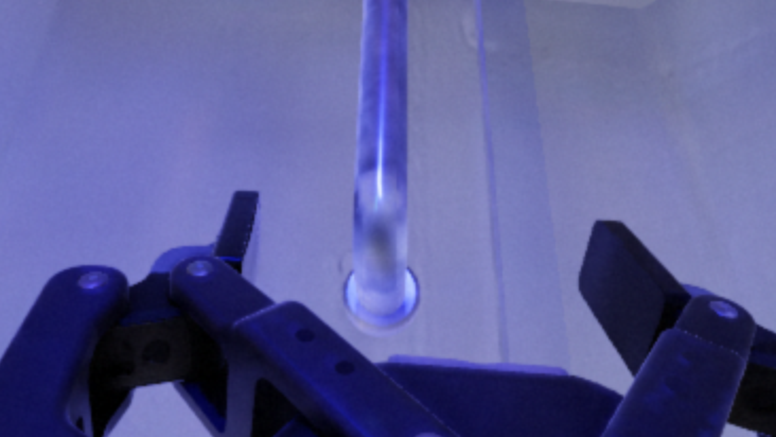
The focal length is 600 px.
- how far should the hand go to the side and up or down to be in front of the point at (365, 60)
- Left by 0.5 inches, up by 0.9 inches
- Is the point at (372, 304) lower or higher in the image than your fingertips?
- Lower
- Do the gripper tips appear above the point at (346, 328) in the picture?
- Yes
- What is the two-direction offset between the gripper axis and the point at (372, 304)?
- Left by 0.4 inches, down by 2.5 inches
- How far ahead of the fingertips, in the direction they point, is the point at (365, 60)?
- 4.1 inches
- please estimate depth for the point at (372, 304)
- 9.6 inches
